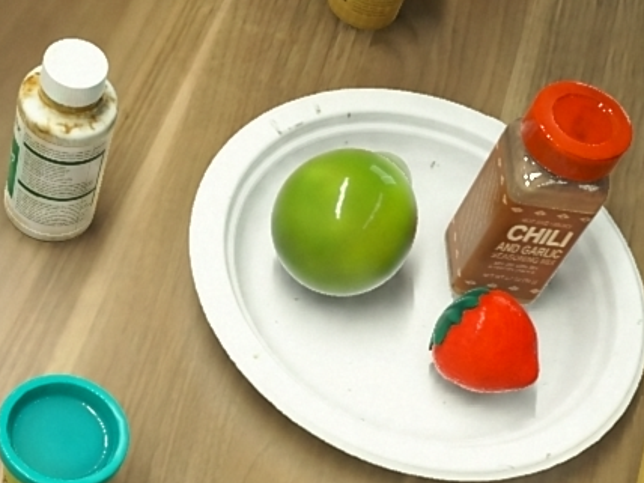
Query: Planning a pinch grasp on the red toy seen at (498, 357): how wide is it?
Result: 47 mm
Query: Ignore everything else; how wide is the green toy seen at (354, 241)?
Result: 64 mm
